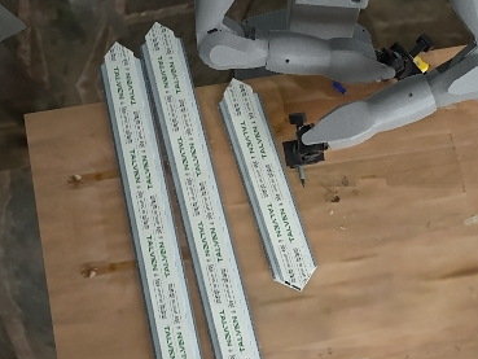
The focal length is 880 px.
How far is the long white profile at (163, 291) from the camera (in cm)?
221.8
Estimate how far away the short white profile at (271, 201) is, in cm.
242.9
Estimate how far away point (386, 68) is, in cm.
223.1
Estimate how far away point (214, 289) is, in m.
2.26
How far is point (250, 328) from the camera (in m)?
2.27
